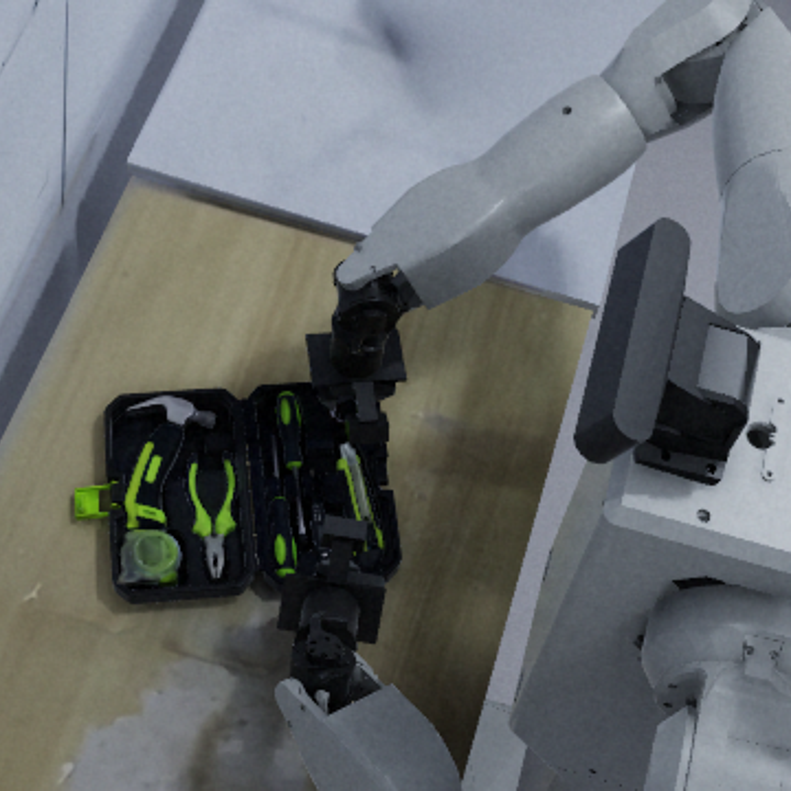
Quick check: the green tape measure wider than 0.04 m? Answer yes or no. Yes.
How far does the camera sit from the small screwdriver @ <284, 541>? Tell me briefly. 1.76 m, roughly.
